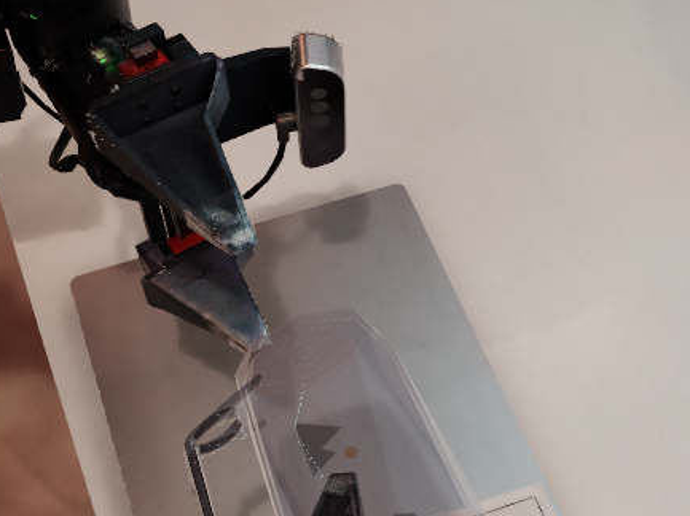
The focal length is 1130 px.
Of pixel (606, 330) and the clear plastic container near (360, 400), the one in front from the camera's view is the clear plastic container near (360, 400).
Comparing pixel (273, 263) and pixel (410, 78), the smaller distance from the camera belongs to pixel (273, 263).
Between pixel (582, 115) and pixel (459, 365), the greater distance from the camera belongs to pixel (582, 115).
Seen from the camera, pixel (419, 277) lies at a depth of 72 centimeters.
The real-world distance between pixel (112, 349) and the clear plastic container near (360, 400) is approximately 28 centimeters.
In this image, the depth of pixel (112, 349) is roughly 69 centimeters.
